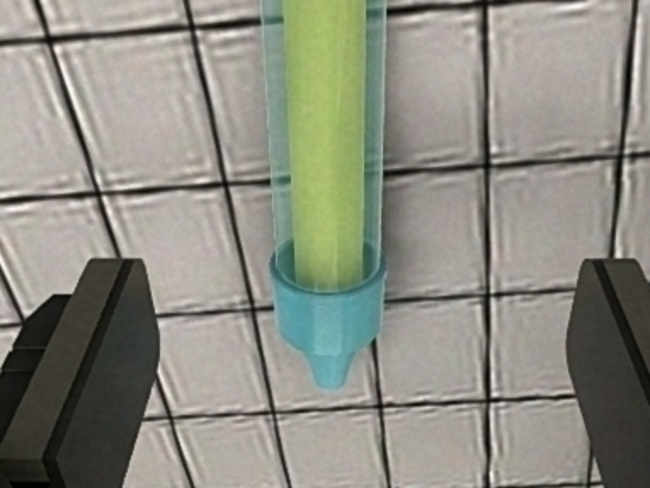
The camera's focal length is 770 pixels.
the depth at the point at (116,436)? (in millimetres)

It's roughly 105mm from the lens.

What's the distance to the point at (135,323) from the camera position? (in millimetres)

Its depth is about 112mm.

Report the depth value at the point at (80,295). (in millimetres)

The depth is 106mm.

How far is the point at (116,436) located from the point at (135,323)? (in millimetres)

16mm

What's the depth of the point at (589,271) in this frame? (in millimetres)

About 109mm from the camera.

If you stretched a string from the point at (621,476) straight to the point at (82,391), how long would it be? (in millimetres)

67mm or so.

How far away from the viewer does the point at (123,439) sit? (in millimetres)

That's 108mm.

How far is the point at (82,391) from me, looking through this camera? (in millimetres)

Looks like 92mm.

